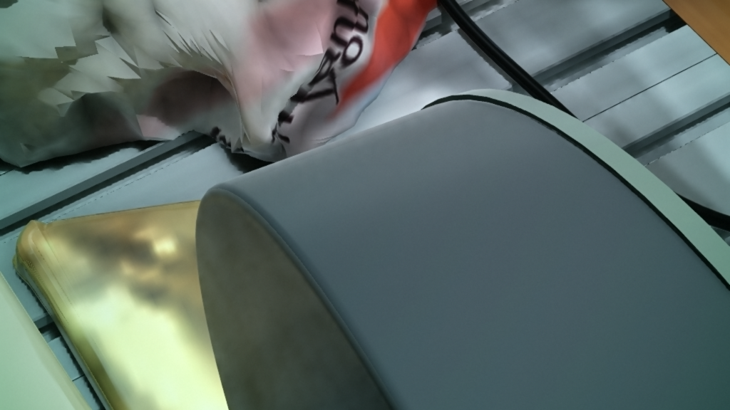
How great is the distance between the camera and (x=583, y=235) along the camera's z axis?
20.4 centimetres

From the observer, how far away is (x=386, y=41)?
0.546 metres

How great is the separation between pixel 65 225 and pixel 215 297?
0.630ft

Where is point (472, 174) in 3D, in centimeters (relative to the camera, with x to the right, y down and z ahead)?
(1.6, -0.5, 22.3)

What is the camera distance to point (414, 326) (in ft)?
0.639

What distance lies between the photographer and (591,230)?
0.671 ft

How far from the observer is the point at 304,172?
24.3cm

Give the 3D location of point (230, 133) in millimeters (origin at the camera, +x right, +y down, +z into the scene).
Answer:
(-47, -25, 523)

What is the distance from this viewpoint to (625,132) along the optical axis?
535 mm

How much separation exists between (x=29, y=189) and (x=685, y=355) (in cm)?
37.5

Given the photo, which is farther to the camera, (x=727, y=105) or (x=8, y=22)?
(x=727, y=105)

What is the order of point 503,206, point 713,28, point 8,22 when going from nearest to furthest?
point 503,206 → point 8,22 → point 713,28

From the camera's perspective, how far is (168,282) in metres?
0.478

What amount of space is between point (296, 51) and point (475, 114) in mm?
255

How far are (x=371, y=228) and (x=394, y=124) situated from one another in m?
0.050

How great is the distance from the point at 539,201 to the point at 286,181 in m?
0.047

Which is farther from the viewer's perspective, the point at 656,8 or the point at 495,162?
the point at 656,8

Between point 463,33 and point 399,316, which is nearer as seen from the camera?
point 399,316

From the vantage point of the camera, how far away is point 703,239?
0.653 ft

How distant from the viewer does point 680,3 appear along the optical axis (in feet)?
1.870

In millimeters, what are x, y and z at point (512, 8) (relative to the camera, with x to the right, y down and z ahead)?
(56, -75, 573)

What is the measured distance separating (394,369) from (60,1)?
29.1 cm

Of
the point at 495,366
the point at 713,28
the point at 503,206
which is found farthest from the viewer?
the point at 713,28
